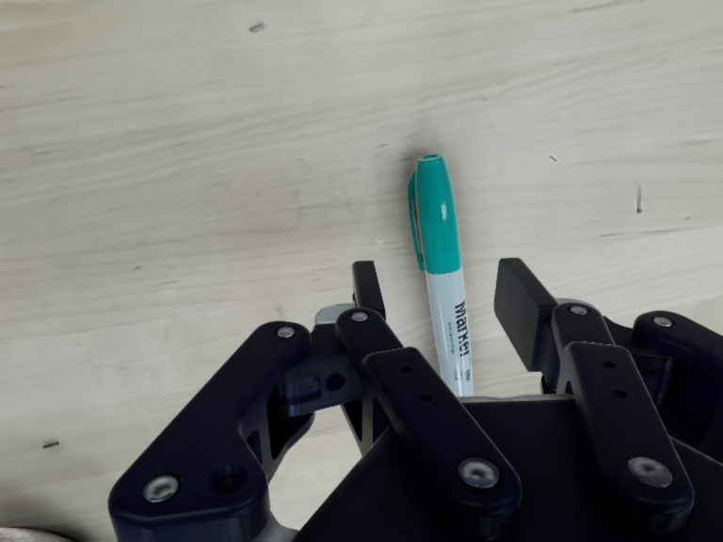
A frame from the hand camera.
Question: what is distance of the marker at (452, 333) to the camera
Answer: 0.227 m

Question: Given the surface at (502, 230) and the surface at (208, 471), return the one farther from the camera.
Answer: the surface at (502, 230)

Question: Depth estimate for the surface at (46, 386), please.
Answer: 0.240 m

Question: Of the two, the surface at (171, 163) and the surface at (334, 534), which one is farther back?
Answer: the surface at (171, 163)

Question: Which is closest to the camera between the surface at (138, 35) and the surface at (189, 241)?
Answer: the surface at (138, 35)

Question: Please give distance of the marker at (452, 333) from the surface at (138, 35).
Answer: 0.179 m

